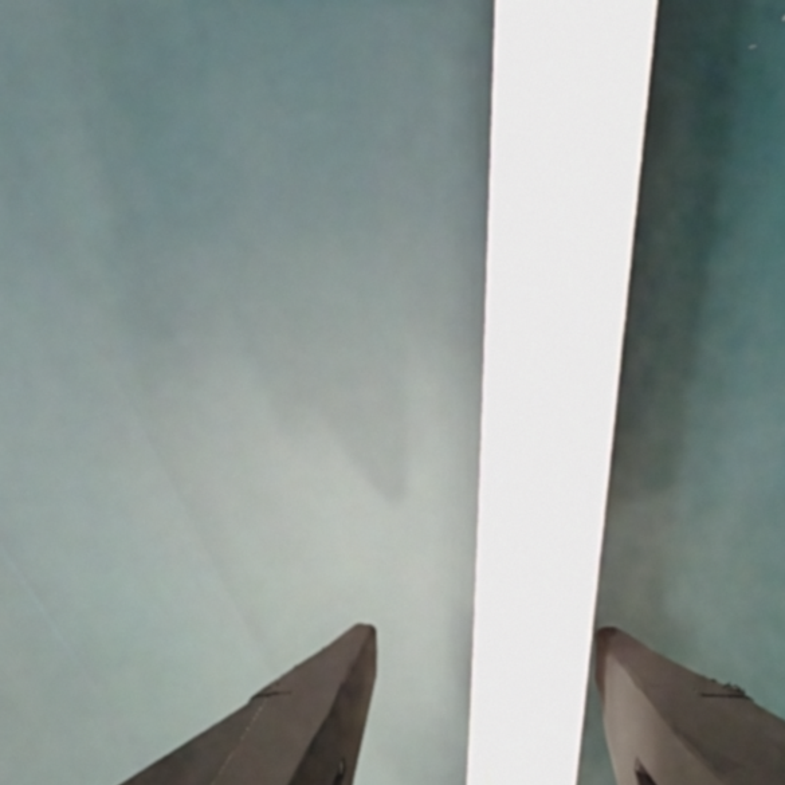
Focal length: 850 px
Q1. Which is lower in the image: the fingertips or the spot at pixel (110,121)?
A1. In the image, the fingertips appear lower than the spot at pixel (110,121).

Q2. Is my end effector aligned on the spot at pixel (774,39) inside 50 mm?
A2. no

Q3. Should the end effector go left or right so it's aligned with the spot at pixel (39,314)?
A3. For the spot at pixel (39,314), it's left.

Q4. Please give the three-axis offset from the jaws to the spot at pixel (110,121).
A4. Looks like 61 mm left, 78 mm up and 35 mm forward.

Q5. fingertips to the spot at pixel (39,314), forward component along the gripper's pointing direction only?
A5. About 35 mm.

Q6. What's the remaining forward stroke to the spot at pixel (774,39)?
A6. Approx. 34 mm.

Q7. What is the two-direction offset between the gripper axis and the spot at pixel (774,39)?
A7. The alignment correction needed for the spot at pixel (774,39) in the gripper's own frame is 45 mm right and 90 mm up.

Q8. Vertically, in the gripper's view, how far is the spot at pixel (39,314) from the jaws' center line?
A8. Estimate: 45 mm up.

